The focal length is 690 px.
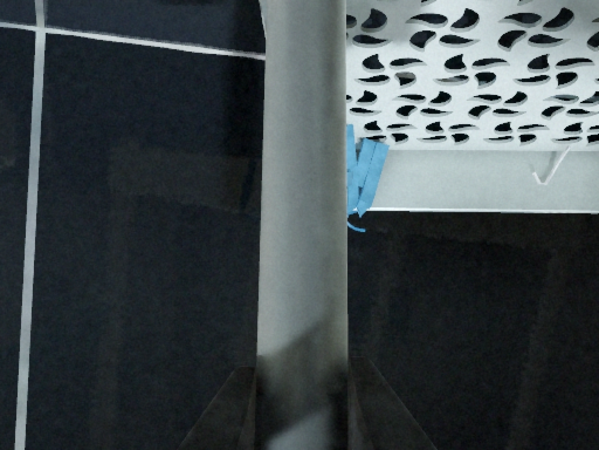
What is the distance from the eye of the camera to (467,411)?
1.166 ft

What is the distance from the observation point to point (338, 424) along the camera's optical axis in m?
0.105

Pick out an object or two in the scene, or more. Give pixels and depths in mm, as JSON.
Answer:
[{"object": "white perforated tray", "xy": [535, 163], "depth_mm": 308}]

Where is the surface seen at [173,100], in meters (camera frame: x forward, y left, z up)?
(0.317, 0.058, 0.057)

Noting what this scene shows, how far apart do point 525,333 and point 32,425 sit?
0.814ft

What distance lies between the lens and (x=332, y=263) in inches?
4.32

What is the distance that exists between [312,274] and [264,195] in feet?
0.054

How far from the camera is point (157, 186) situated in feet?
1.024

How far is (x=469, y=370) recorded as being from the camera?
1.173ft

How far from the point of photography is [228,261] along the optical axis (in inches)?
12.61

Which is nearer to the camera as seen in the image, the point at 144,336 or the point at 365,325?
the point at 144,336

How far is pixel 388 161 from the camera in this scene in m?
0.312

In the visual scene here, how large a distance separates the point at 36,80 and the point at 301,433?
0.803ft

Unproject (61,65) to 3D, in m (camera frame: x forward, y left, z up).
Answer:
(0.302, 0.104, 0.070)

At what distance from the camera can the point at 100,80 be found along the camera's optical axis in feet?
1.007

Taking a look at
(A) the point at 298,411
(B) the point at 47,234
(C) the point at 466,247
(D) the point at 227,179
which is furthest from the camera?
(C) the point at 466,247

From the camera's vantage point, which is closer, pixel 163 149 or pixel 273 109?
pixel 273 109

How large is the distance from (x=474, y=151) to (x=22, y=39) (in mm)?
204
